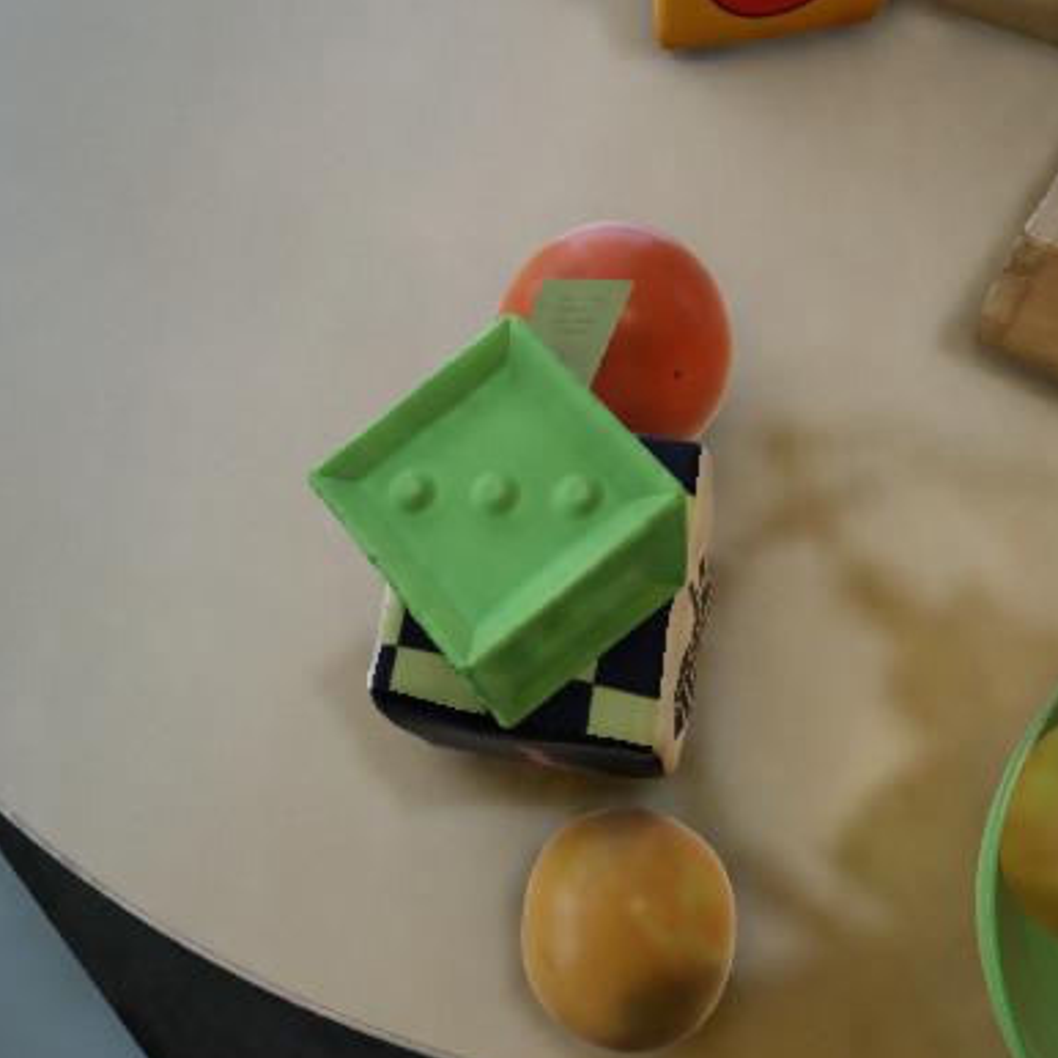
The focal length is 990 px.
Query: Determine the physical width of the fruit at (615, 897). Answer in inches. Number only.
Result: 2.2
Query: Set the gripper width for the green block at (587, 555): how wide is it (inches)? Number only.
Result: 2.1
